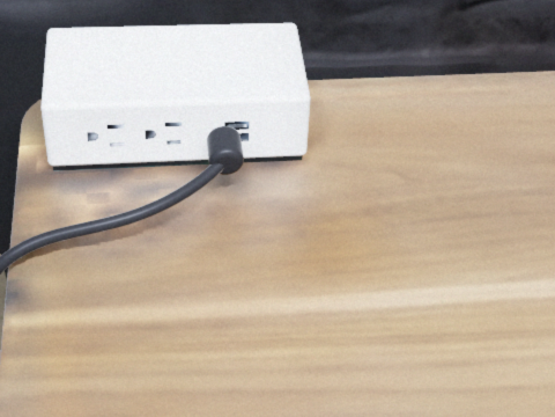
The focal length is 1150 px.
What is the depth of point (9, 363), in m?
0.530
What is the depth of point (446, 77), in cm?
71.3
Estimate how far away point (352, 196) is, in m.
0.630
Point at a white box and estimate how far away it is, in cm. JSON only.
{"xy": [250, 85], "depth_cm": 61.8}
